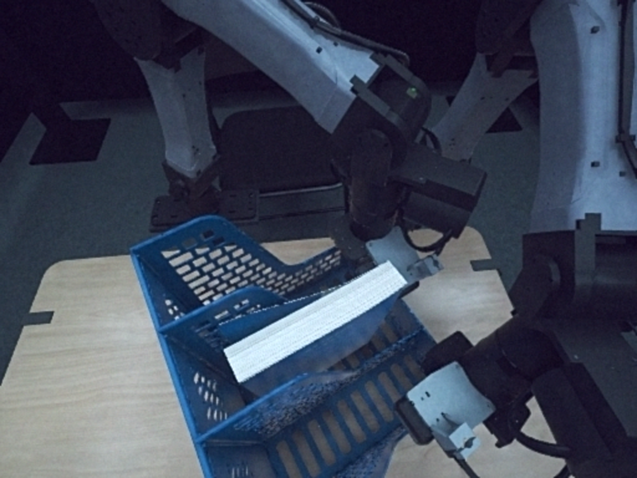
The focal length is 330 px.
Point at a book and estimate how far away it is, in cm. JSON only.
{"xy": [269, 335], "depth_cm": 27.8}
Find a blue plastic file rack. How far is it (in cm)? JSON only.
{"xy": [244, 448], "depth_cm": 32.7}
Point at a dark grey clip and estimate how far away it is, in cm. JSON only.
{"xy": [41, 318], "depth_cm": 53.2}
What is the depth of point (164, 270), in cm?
32.4
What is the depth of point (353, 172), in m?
0.308
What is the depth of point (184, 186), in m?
0.520
